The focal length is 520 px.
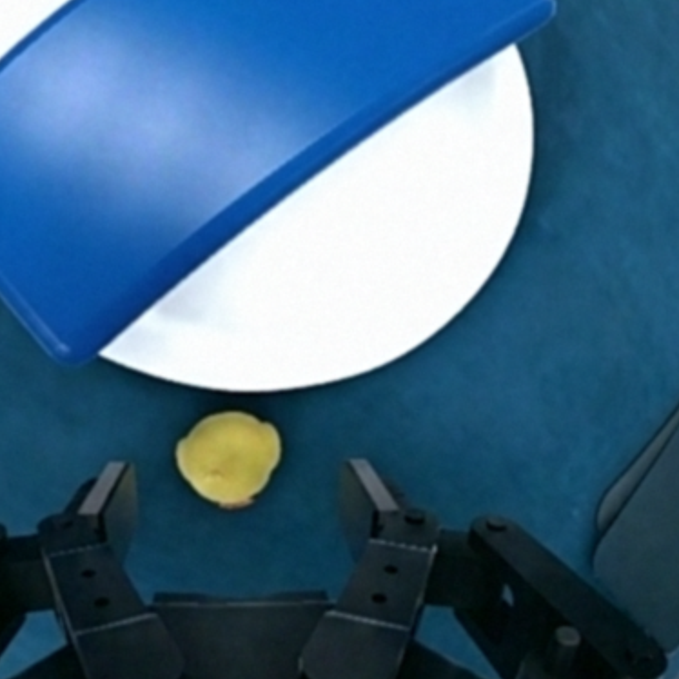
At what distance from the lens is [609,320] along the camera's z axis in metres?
0.213

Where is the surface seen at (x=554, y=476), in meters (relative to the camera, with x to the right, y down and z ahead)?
(0.100, 0.058, 0.219)

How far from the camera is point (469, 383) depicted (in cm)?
20.3

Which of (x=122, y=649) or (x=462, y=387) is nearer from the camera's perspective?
(x=122, y=649)

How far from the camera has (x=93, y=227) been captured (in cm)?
11.6

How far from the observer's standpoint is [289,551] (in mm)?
198

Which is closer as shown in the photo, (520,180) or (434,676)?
(434,676)

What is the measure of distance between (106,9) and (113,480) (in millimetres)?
126

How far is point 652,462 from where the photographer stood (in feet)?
0.750

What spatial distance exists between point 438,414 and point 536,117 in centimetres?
12.9

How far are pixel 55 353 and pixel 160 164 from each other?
0.055 meters

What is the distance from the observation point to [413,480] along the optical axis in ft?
0.670

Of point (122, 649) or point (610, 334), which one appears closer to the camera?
point (122, 649)

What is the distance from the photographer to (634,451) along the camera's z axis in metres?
0.228

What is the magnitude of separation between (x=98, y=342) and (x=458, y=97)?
0.509ft

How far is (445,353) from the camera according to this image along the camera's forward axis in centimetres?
19.9

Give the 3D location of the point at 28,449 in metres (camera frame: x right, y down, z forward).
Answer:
(-0.119, 0.041, 0.171)
